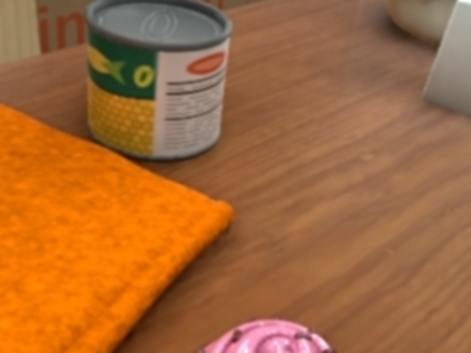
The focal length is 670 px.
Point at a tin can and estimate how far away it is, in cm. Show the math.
Location: (140, 134)
Edges: (88, 100), (220, 115)
Size in pixels = √((220 − 88)² + (115 − 100)²) = 133 px
True size ≈ 6.0 cm
Depth = focal length × true size ÷ size in pixels = 670 × 6.0 ÷ 133 = 30.2 cm
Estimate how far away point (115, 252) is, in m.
0.232
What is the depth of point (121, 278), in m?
0.221
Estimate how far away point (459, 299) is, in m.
0.258
